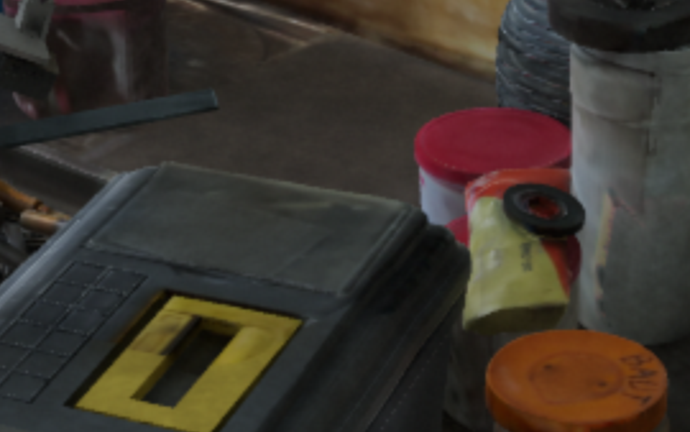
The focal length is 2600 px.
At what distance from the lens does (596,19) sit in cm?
165.3

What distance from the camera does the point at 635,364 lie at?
1.436 metres

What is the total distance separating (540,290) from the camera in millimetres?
1546

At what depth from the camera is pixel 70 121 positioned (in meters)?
1.802

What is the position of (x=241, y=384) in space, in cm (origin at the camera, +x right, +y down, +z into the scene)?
(-5.3, 8.7, 133.6)

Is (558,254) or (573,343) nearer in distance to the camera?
(573,343)

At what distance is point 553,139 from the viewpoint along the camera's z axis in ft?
5.854

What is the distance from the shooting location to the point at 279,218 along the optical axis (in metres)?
1.485

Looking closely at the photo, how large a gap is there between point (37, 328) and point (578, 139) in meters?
0.480

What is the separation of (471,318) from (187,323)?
227 mm

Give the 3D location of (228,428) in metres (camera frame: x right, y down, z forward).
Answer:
(-0.058, 0.106, 1.297)

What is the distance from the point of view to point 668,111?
1.679m

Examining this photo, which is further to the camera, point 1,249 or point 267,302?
point 1,249

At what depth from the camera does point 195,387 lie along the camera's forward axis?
4.375 ft

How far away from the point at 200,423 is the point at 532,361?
0.730 ft

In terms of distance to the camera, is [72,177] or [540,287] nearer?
[540,287]

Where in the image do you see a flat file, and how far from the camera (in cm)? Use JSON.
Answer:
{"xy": [129, 118], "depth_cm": 180.2}

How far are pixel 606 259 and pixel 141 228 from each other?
0.394 metres
